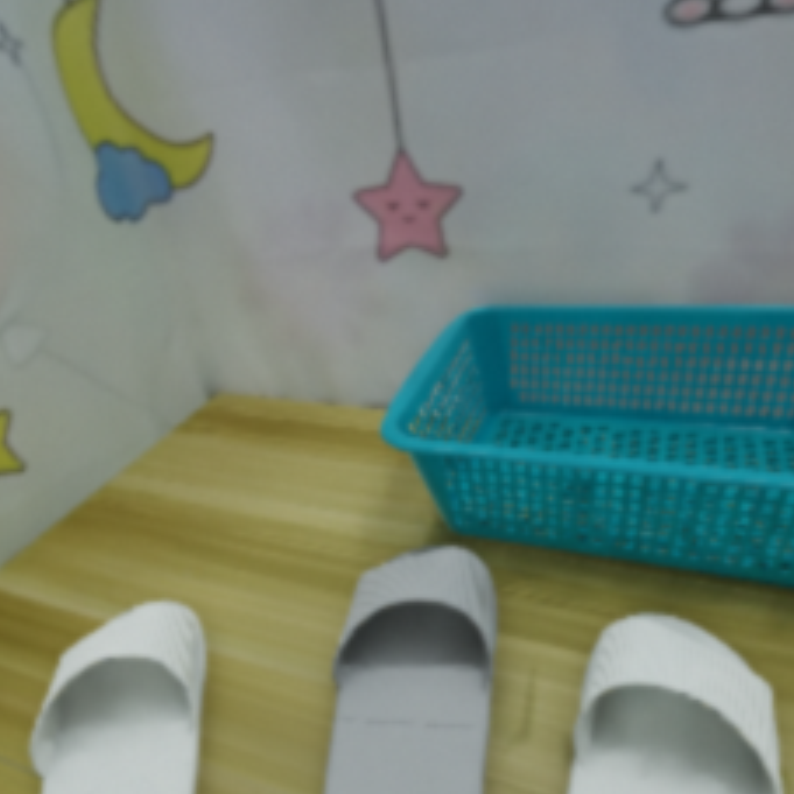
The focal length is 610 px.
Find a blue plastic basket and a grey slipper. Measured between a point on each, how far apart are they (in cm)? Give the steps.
Blue plastic basket: pixel (792, 438), depth ≈ 52.1 cm
Grey slipper: pixel (424, 617), depth ≈ 41.9 cm
Difference across the image ≈ 34.6 cm
Depth difference = 52.1 - 41.9 = 10.2 cm
Total distance = √(difference across the image² + depth difference²) = √(34.6² + 10.2²) = 36.1 cm
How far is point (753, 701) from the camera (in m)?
0.314
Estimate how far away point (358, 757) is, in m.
0.343
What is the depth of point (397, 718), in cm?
35.9
